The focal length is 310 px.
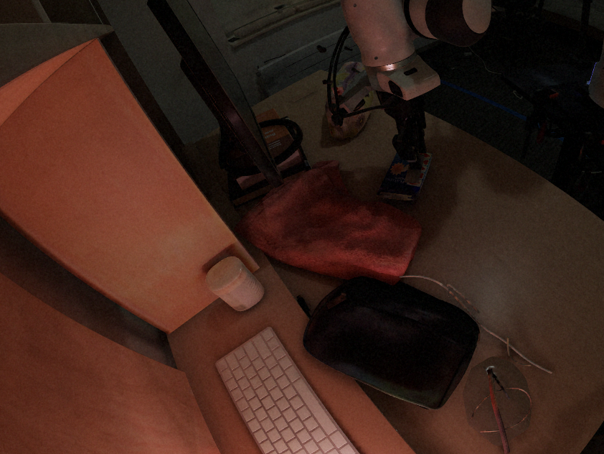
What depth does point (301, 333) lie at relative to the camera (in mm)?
457

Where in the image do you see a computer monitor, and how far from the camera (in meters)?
(242, 124), 0.376 meters

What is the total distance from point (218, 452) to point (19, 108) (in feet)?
1.689

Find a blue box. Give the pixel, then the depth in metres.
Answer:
[395,177], 0.572 metres

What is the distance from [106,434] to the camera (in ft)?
0.711

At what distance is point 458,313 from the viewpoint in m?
0.380

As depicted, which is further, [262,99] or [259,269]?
[262,99]

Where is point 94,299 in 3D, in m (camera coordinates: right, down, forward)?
(-0.329, 0.114, 0.401)

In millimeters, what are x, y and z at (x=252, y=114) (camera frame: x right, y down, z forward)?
(-105, -235, 612)

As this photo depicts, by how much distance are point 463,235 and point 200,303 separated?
488 millimetres

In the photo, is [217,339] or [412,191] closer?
[217,339]

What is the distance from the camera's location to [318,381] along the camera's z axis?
40.3 centimetres

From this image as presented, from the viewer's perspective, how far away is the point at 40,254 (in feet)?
1.062

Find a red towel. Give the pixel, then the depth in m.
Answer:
[375,248], 0.460 m

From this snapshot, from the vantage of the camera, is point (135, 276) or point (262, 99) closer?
point (135, 276)

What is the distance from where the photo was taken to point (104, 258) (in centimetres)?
37.1

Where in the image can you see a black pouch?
(439, 345)

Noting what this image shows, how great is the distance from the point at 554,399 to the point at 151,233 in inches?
24.47

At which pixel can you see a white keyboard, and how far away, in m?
(285, 442), 0.355 m

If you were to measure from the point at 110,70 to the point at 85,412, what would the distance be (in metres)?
0.345

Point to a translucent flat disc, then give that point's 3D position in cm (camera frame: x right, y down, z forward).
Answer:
[478, 391], at (24.0, 22.9, 33.3)

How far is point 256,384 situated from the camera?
42.0 cm

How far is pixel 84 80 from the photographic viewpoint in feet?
0.779
